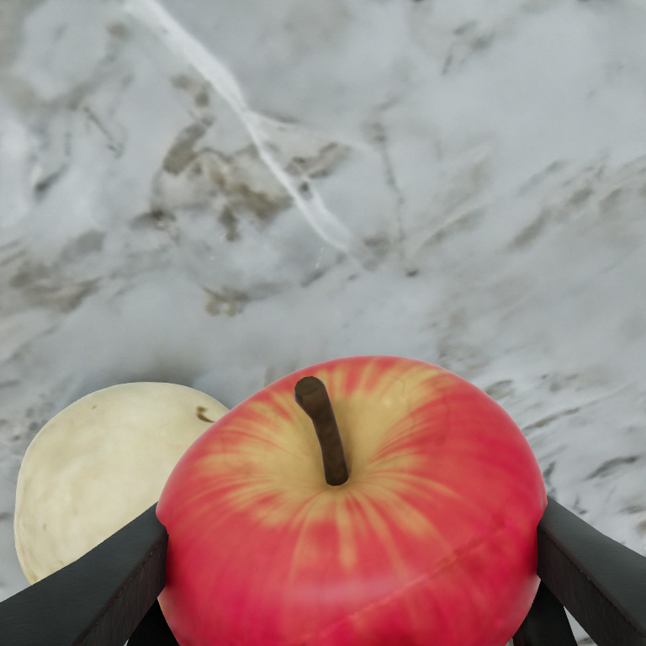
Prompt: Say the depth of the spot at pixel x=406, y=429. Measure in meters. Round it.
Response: 0.13 m

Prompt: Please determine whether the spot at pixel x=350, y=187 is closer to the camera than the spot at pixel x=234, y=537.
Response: no

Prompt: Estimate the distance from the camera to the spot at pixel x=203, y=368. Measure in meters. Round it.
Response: 0.25 m

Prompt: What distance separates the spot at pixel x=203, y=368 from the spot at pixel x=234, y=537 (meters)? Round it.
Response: 0.14 m

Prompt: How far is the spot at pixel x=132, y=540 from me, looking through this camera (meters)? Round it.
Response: 0.12 m

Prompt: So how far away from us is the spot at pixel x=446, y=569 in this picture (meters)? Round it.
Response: 0.11 m

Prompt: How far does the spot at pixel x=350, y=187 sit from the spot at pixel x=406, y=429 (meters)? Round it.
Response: 0.12 m

